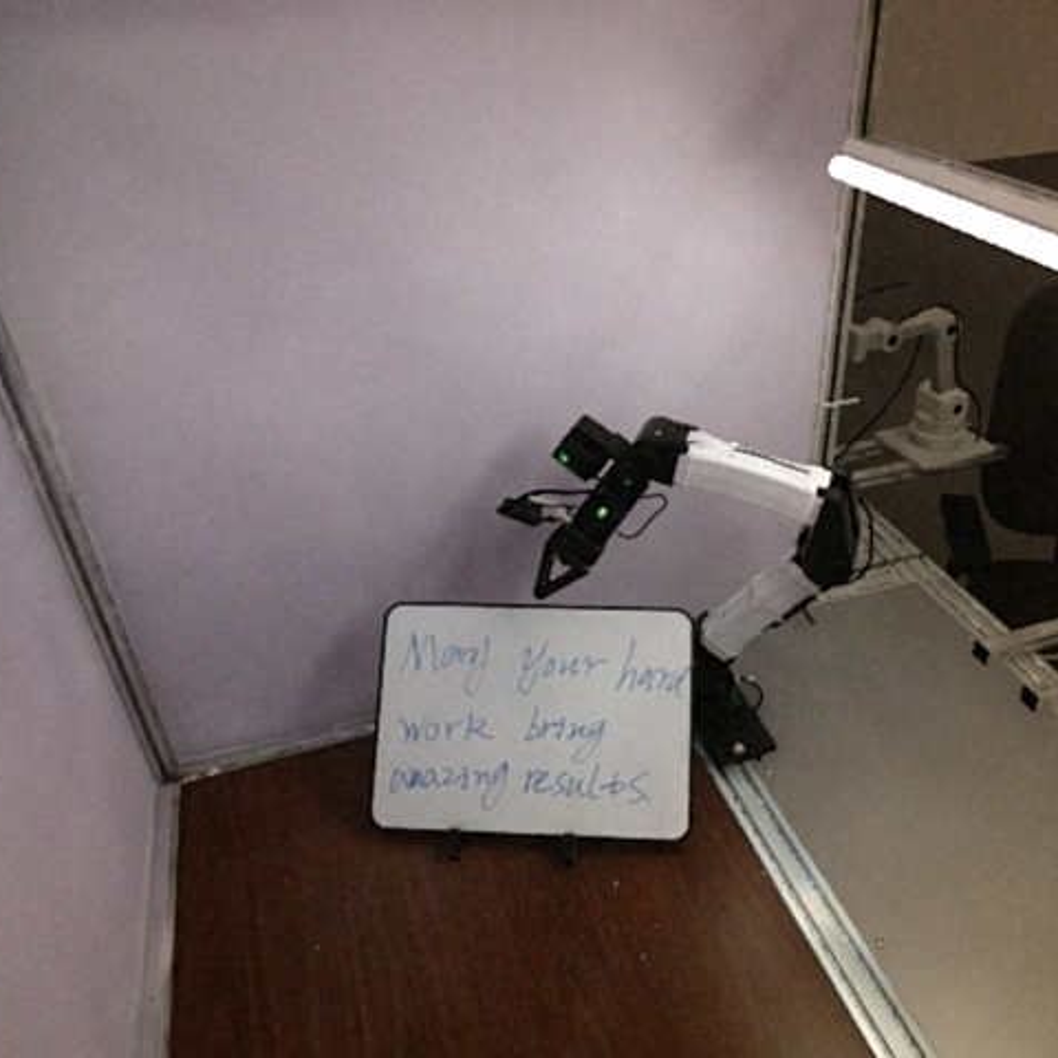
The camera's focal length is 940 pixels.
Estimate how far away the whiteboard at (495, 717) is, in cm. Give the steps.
Actual size ≈ 41.8 cm
Edges: (377, 713), (694, 726)
Apparent size = √((694 − 377)² + (726 − 713)²) = 317 px
Distance = focal length × actual size ÷ apparent size = 940 × 41.8 ÷ 317 = 123.9 cm
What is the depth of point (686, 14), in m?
1.08
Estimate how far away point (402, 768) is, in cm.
122.8
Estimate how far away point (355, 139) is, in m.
1.04
